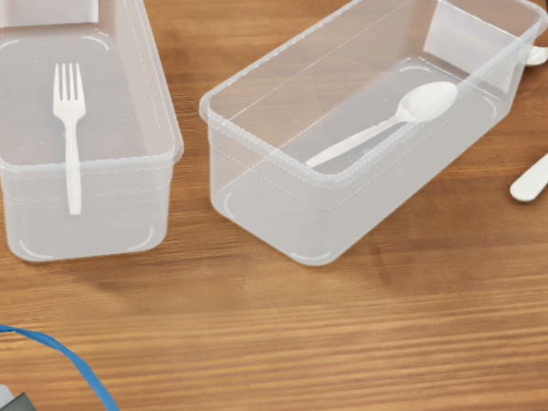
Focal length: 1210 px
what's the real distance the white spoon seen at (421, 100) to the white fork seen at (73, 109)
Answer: 0.30 meters
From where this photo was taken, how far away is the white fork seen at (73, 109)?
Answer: 1.01 meters
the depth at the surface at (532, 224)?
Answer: 0.96 meters
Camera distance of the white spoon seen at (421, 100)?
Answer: 1.06 meters
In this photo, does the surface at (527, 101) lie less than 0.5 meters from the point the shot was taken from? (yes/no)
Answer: No
